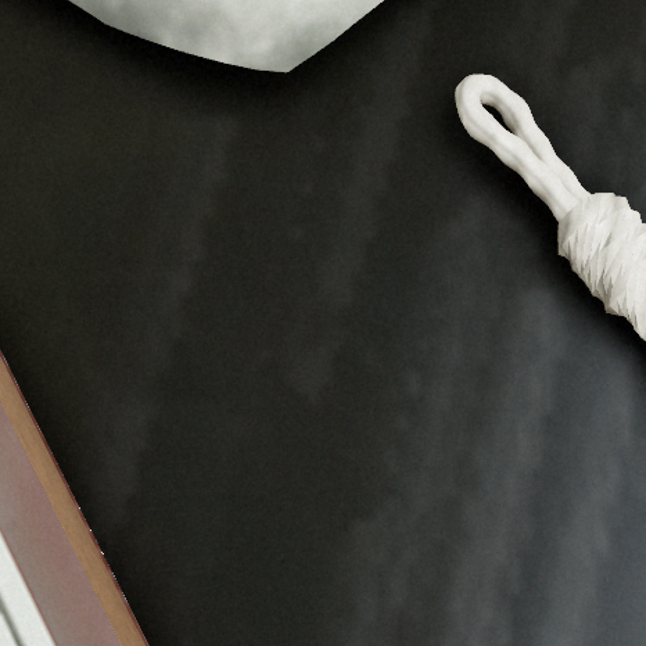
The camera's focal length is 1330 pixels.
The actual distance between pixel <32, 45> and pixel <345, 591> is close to 0.122 metres.
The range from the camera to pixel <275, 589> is 0.234 metres.
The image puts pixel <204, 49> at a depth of 0.242 metres.
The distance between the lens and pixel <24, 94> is 0.262 metres.
